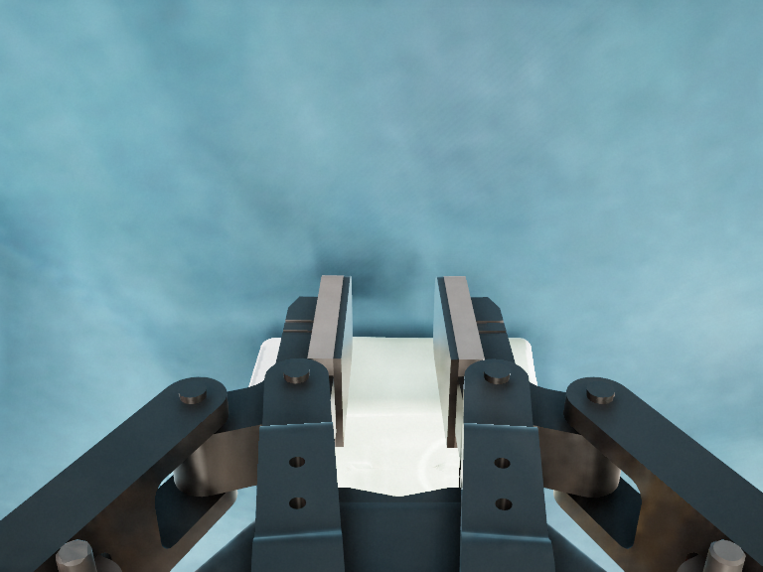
**Question:** Left of the end effector or right of it, where's the spot at pixel x=714, y=281? Reply in plain English.
**Answer:** Pretty sure it's right.

**Question:** left or right of the gripper, the spot at pixel x=274, y=211? Reply in plain English.
**Answer:** I'm going with left.

**Question:** left/right distance from the fingertips to the spot at pixel x=364, y=135
Use centimetres. Reply in plain English.
**Answer:** Looks like 0.6 cm to the left.

**Question:** Robot, how far forward along the approach axis is the spot at pixel x=364, y=135 from your fingertips in centimetres? Reply in plain English.
**Answer:** 0.6 cm or so.

**Question:** how far do the fingers have to go forward to get to the spot at pixel x=714, y=281
Use centimetres. Reply in plain English.
**Answer:** Something like 1.7 cm.

**Question:** up or down in the cam view to aim at the spot at pixel x=274, y=211
Reply in plain English.
**Answer:** Nudge it up.

